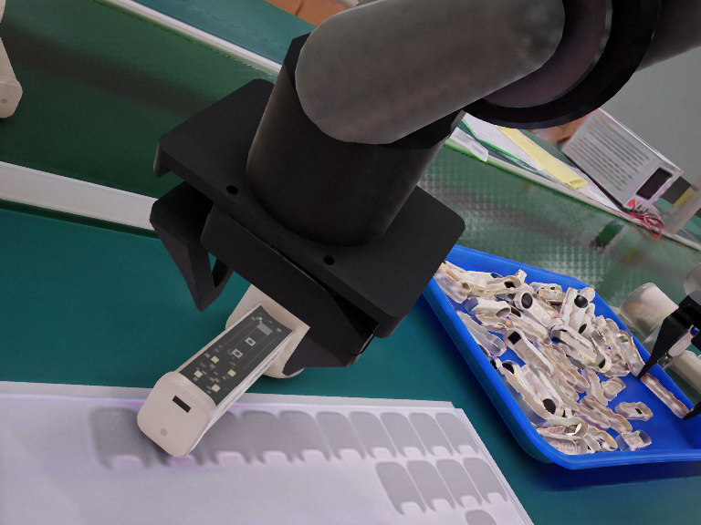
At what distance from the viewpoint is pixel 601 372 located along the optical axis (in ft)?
2.233

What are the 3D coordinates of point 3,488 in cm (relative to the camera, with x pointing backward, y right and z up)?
(-25.7, -13.5, -8.8)

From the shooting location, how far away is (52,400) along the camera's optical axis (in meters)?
0.300

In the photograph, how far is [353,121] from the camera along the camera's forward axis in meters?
0.177

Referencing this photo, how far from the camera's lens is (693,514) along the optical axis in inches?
22.34

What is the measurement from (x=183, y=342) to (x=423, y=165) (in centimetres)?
22.6

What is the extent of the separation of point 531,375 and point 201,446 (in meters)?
0.328

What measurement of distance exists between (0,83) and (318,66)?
1.121 feet

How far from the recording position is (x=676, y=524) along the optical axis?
53.7 cm

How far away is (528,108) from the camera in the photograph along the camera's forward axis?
0.160 metres

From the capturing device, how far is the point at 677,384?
81.8cm

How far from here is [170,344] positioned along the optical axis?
0.375 m

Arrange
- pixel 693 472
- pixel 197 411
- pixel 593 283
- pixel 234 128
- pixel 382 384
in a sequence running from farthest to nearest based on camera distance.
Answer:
pixel 593 283
pixel 693 472
pixel 382 384
pixel 197 411
pixel 234 128

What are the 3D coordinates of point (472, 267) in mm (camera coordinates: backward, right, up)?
(-671, 124, -5)

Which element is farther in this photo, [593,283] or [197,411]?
[593,283]

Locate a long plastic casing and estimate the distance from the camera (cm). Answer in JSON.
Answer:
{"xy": [684, 410], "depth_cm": 67.3}

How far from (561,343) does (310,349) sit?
47.9 centimetres

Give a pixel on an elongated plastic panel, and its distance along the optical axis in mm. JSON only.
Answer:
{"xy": [592, 380], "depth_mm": 655}

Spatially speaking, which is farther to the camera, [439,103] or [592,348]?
[592,348]
